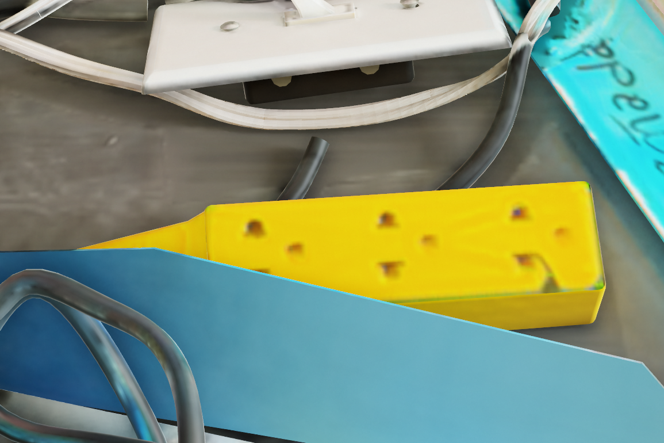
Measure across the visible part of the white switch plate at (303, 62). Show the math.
Actual size: about 11.5 cm
Edges: (146, 58), (498, 9)
Apparent size = sqrt((498 - 146)^2 + (58 - 9)^2) = 355 px
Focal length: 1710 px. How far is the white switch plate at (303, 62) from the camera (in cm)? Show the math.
Distance from the camera = focal length * actual size / apparent size = 1710 * 11.5 / 355 = 55.4 cm
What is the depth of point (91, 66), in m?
0.575
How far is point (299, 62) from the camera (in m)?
0.538
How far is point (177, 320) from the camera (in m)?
0.487
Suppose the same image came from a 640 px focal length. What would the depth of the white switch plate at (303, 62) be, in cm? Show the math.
Distance from the camera = focal length * actual size / apparent size = 640 * 11.5 / 355 = 20.7 cm
